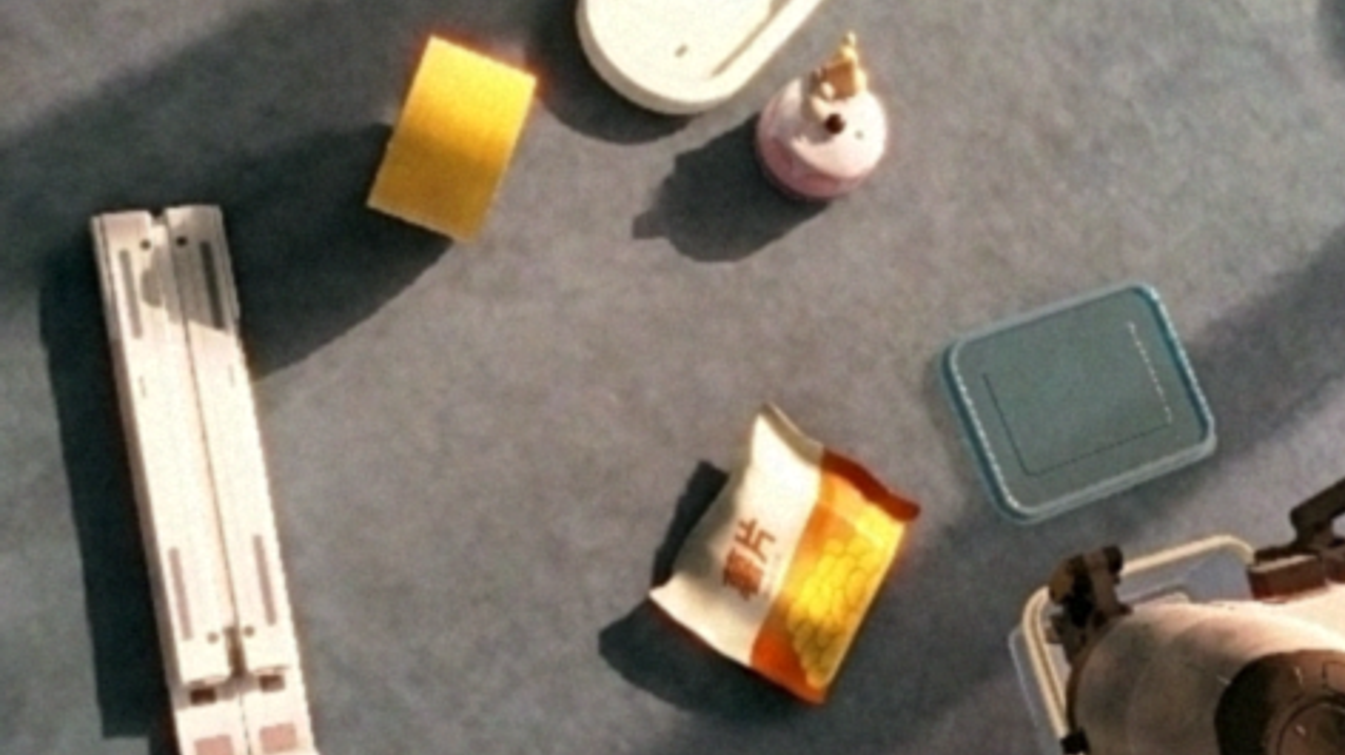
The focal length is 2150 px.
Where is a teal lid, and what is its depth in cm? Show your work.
Position in the image: (1072, 411)
Edge pixels: (1040, 307), (1112, 492)
Span in pixels = √((1112 − 1040)² + (492 − 307)²) = 199 px
Physical span ≈ 11.0 cm
Depth = focal length × physical span ÷ span in pixels = 2150 × 11.0 ÷ 199 = 118.8 cm
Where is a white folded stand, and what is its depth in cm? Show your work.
Position in the image: (226, 619)
Edge pixels: (137, 503), (264, 480)
Span in pixels = √((264 − 137)² + (503 − 480)²) = 129 px
Physical span ≈ 5.8 cm
Depth = focal length × physical span ÷ span in pixels = 2150 × 5.8 ÷ 129 = 96.7 cm
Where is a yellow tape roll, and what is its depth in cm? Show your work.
Position in the image: (454, 98)
Edge pixels: (420, 224), (484, 57)
Span in pixels = √((484 − 420)² + (224 − 57)²) = 179 px
Physical span ≈ 8.8 cm
Depth = focal length × physical span ÷ span in pixels = 2150 × 8.8 ÷ 179 = 105.7 cm
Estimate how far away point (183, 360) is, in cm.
101.5
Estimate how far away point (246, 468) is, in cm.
100.9
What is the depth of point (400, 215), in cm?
105.4
